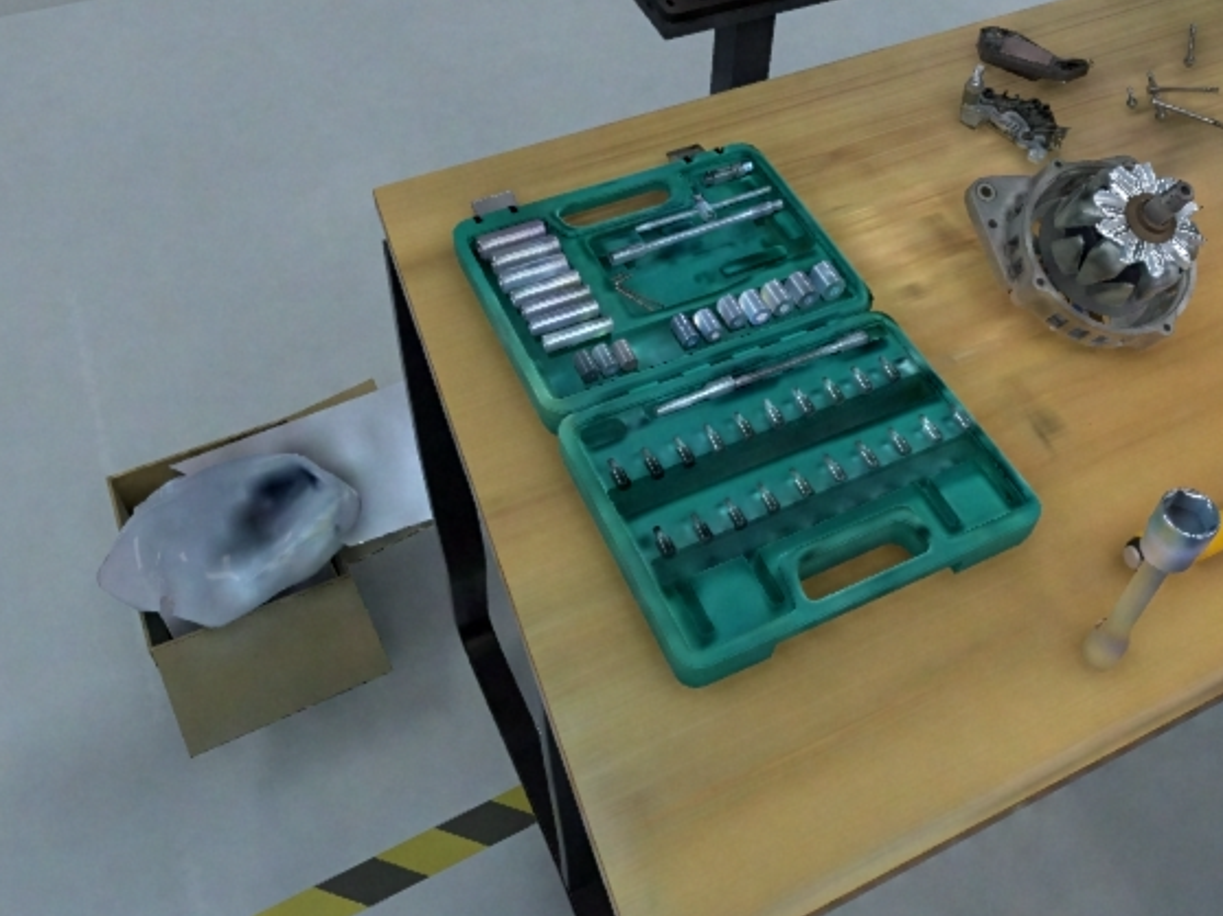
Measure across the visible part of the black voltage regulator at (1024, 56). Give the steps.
Actual size ~ 9.6 cm
Edge pixels: (977, 38), (1080, 77)
Apparent size = sqrt((1080 - 977)**2 + (77 - 38)**2) = 110 px
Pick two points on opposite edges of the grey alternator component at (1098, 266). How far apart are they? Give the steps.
Actual size ~ 14.6 cm
Edge pixels: (1052, 157), (1131, 345)
Apparent size = sqrt((1131 - 1052)**2 + (345 - 157)**2) = 204 px
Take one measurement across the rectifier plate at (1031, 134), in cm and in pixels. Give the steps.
Actual size ~ 9.5 cm
Edge pixels: (962, 90), (1062, 146)
Apparent size = sqrt((1062 - 962)**2 + (146 - 90)**2) = 115 px
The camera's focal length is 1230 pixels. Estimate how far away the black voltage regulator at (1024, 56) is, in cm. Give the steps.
Distance = focal length * actual size / apparent size = 1230 * 9.6 / 110 = 107.3 cm
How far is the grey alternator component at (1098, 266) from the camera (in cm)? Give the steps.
Distance = focal length * actual size / apparent size = 1230 * 14.6 / 204 = 88.0 cm
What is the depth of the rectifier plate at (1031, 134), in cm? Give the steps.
Distance = focal length * actual size / apparent size = 1230 * 9.5 / 115 = 101.6 cm
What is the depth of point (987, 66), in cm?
110.7
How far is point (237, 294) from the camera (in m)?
1.88
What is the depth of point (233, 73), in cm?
224.2
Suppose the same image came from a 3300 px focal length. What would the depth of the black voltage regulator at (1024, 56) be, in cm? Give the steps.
Distance = focal length * actual size / apparent size = 3300 * 9.6 / 110 = 288.0 cm
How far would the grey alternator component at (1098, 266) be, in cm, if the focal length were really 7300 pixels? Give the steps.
Distance = focal length * actual size / apparent size = 7300 * 14.6 / 204 = 522.5 cm
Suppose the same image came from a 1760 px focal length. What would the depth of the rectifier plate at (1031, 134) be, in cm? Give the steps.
Distance = focal length * actual size / apparent size = 1760 * 9.5 / 115 = 145.4 cm
